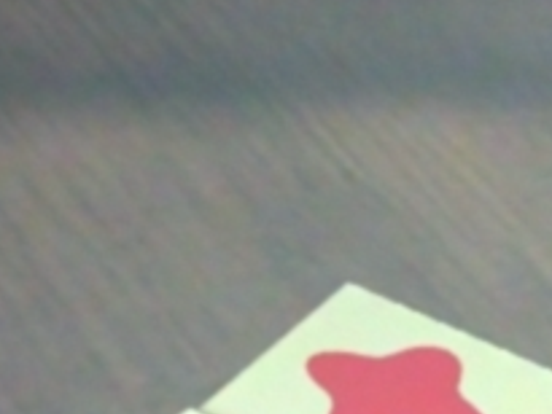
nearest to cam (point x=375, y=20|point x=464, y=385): point x=464, y=385
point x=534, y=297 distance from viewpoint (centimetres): 44
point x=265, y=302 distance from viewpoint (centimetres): 44
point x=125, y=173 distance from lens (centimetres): 46
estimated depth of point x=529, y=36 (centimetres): 49
